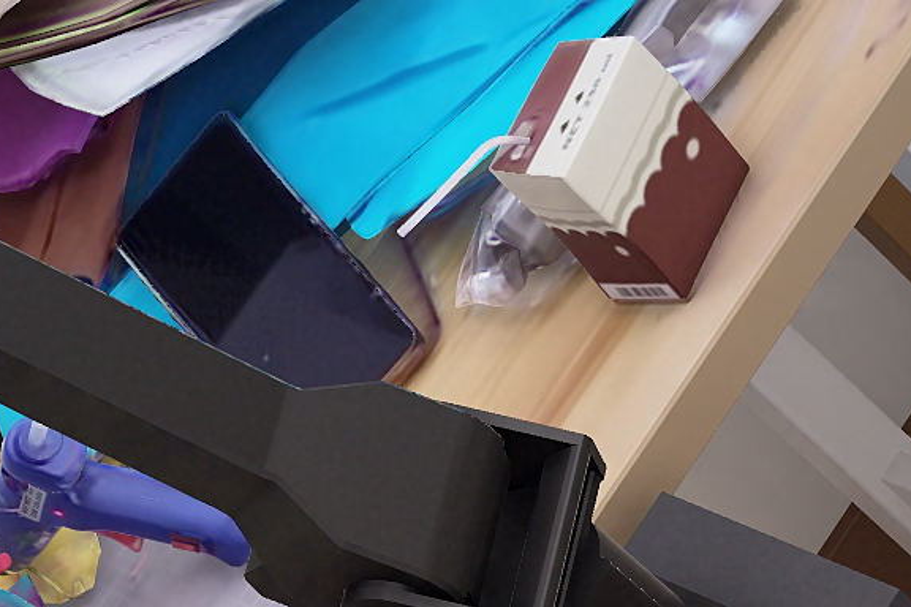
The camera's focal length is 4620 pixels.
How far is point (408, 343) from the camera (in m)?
1.856
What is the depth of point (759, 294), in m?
1.754
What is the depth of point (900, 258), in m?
2.557
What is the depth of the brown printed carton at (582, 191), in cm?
178.3
